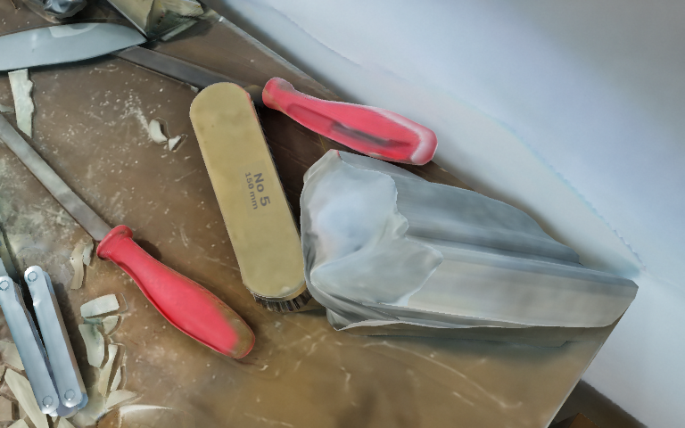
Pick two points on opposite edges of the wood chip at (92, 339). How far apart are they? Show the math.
Real size ≈ 2.9 cm
Edge pixels: (88, 323), (100, 366)
Size in pixels = √((100 - 88)² + (366 - 323)²) = 45 px
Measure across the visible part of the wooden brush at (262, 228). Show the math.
Real size ≈ 15.2 cm
Edge pixels: (216, 83), (289, 311)
Size in pixels = √((289 - 216)² + (311 - 83)²) = 239 px
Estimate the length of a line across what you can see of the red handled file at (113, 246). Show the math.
Real size ≈ 2.6 cm
Edge pixels: (102, 260), (129, 228)
Size in pixels = √((129 - 102)² + (260 - 228)²) = 42 px
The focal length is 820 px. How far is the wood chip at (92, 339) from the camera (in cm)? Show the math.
Depth = focal length × real size / size in pixels = 820 × 2.9 / 45 = 52.8 cm
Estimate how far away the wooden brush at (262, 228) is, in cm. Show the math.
Depth = focal length × real size / size in pixels = 820 × 15.2 / 239 = 52.2 cm
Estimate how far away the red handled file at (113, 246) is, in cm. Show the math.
Depth = focal length × real size / size in pixels = 820 × 2.6 / 42 = 50.8 cm
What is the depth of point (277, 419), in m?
0.480
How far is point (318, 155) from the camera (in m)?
0.531
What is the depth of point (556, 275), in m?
0.440
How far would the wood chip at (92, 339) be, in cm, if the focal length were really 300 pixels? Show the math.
Depth = focal length × real size / size in pixels = 300 × 2.9 / 45 = 19.3 cm
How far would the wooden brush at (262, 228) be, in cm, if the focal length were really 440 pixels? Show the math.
Depth = focal length × real size / size in pixels = 440 × 15.2 / 239 = 28.0 cm
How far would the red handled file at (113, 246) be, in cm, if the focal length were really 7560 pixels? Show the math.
Depth = focal length × real size / size in pixels = 7560 × 2.6 / 42 = 468.0 cm
